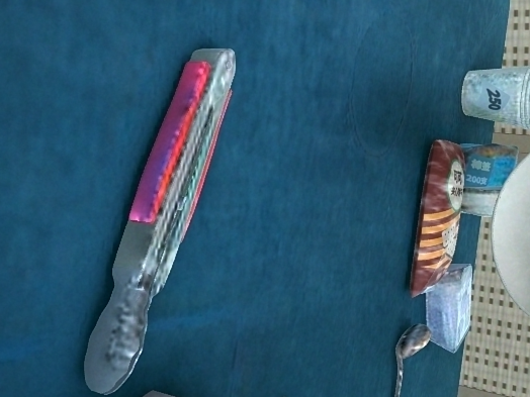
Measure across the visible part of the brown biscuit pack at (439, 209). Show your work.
Physical span ~ 16.7 cm
Edges: (428, 291), (450, 141)
Span in pixels = sqrt((450 - 428)**2 + (291 - 141)**2) = 152 px
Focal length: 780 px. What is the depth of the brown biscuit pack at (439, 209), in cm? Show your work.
Distance from the camera = focal length * physical span / span in pixels = 780 * 16.7 / 152 = 85.7 cm
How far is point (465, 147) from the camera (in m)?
0.89
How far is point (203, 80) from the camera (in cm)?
45.0
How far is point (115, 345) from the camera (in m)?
0.41
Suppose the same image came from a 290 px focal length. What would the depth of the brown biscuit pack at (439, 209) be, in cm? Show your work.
Distance from the camera = focal length * physical span / span in pixels = 290 * 16.7 / 152 = 31.9 cm
